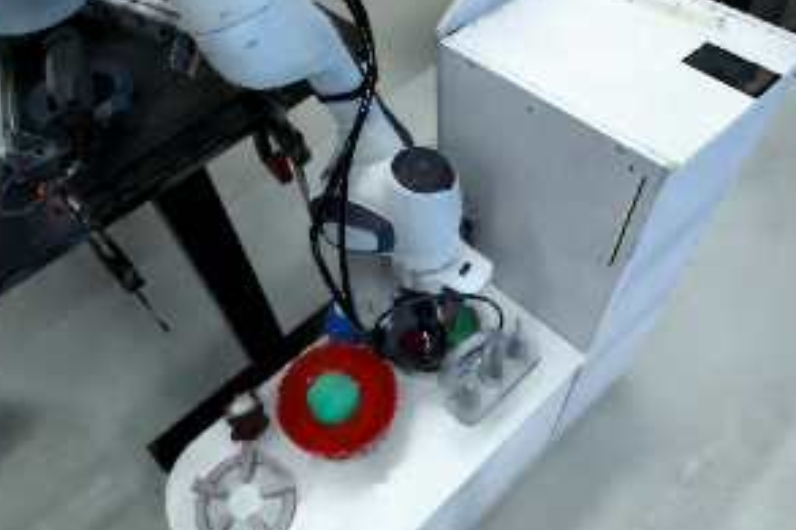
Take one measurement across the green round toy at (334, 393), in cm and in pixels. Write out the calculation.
True span ≈ 6.7 cm
Endpoints: (313, 415), (351, 378)
Apparent span = sqrt((351 - 313)^2 + (415 - 378)^2) = 53 px
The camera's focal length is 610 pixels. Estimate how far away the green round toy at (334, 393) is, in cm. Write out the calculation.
Depth = focal length * true span / apparent span = 610 * 6.7 / 53 = 77.1 cm
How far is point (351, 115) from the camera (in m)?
0.722
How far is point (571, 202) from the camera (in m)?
0.688
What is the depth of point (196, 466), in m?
0.829
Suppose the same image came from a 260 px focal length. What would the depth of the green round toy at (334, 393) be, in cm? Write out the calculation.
Depth = focal length * true span / apparent span = 260 * 6.7 / 53 = 32.9 cm
